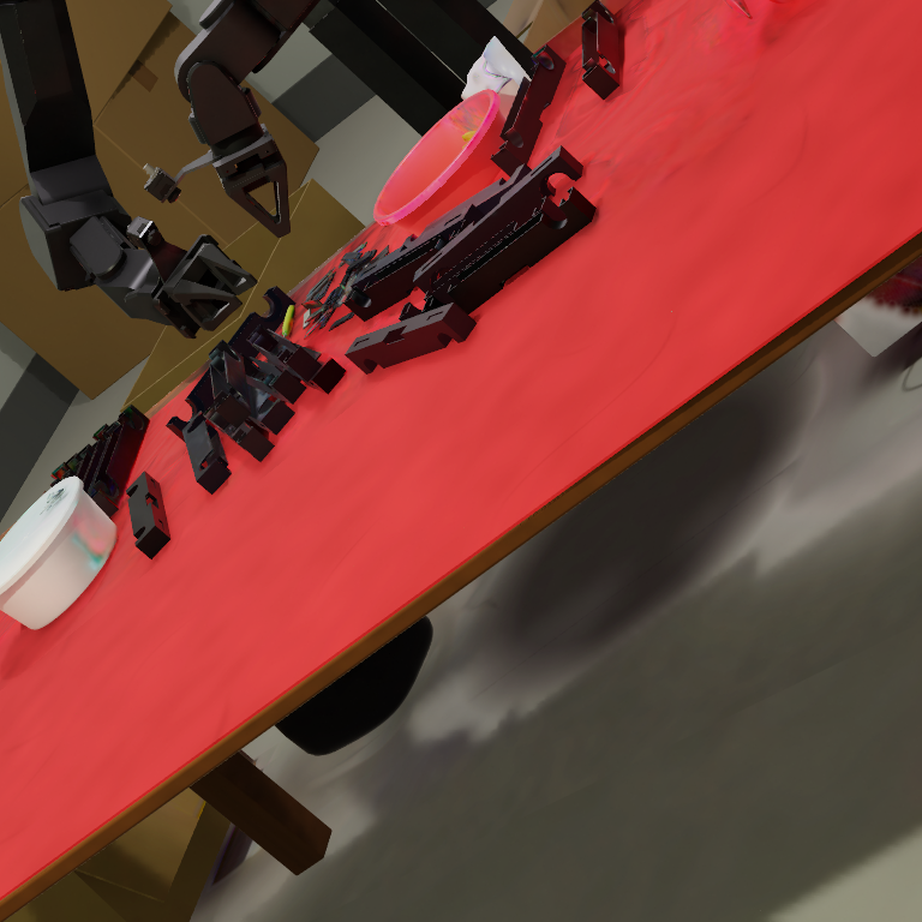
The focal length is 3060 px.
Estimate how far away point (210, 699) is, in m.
2.566
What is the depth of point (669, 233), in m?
2.464
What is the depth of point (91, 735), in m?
2.762
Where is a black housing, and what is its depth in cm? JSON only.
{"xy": [527, 99], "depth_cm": 298.4}
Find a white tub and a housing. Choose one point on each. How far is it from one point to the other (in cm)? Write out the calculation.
White tub: pixel (46, 596), depth ≈ 312.0 cm
Housing: pixel (367, 351), depth ≈ 282.1 cm
Offset in the image plane ≈ 40.3 cm
Depth offset = 312.0 − 282.1 = 29.9 cm
Distance = √(offset in the image plane² + depth offset²) = √(40.3² + 29.9²) = 50.2 cm
